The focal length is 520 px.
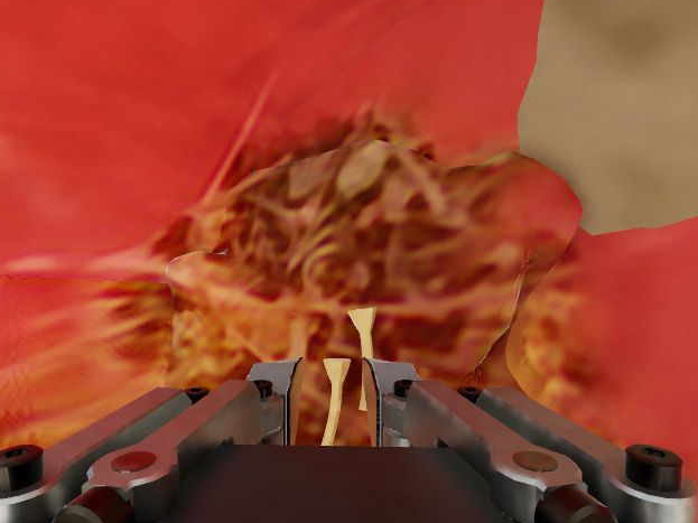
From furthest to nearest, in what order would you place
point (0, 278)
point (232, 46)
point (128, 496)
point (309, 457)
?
point (232, 46) → point (0, 278) → point (309, 457) → point (128, 496)

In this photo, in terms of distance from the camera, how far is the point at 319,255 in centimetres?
21.3

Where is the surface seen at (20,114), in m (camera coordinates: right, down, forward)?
(-0.141, -0.063, 0.215)

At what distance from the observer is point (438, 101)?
0.710 feet

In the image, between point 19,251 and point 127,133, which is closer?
point 19,251

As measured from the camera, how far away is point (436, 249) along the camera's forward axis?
19.0cm

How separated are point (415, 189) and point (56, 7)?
0.537 feet

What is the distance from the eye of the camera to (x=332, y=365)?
0.617 feet

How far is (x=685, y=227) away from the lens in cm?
16.5

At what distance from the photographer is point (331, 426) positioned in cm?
18.8

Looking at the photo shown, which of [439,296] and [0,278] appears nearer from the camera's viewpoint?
[439,296]

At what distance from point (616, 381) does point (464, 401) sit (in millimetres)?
100

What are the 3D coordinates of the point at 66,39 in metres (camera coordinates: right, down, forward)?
(-0.120, -0.094, 0.212)

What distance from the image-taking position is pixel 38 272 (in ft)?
0.72

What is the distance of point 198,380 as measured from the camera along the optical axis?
22.5 centimetres

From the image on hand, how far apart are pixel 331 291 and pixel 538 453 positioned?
0.462ft

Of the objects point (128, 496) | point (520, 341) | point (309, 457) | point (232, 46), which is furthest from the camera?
point (232, 46)

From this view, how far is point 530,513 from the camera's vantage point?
2.55 inches

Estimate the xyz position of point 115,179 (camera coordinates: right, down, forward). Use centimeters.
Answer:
(-11.1, -3.9, 24.1)

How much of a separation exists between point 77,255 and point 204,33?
11.6cm

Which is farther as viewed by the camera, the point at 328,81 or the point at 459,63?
the point at 328,81

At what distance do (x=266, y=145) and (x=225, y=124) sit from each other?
0.02m

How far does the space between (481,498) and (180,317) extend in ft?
0.63
